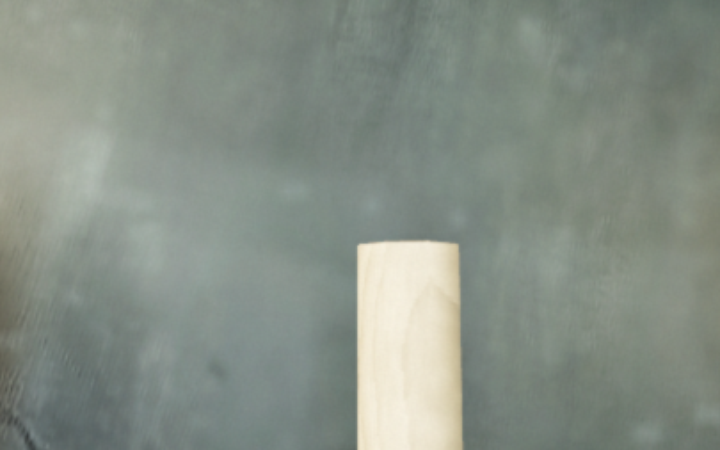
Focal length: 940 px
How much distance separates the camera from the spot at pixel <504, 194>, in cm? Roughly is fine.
22
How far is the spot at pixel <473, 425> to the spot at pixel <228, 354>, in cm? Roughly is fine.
6
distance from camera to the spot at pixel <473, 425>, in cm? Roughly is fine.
21
